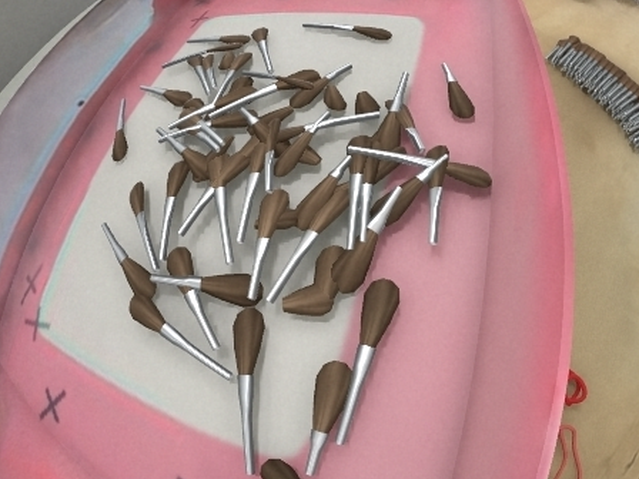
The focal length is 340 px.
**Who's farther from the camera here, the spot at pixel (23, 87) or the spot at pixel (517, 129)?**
The spot at pixel (23, 87).

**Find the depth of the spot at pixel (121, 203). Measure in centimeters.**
13.3 centimetres.

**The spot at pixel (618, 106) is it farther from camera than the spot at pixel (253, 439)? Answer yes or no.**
Yes.

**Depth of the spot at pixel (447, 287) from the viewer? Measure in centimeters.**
9.5 centimetres.

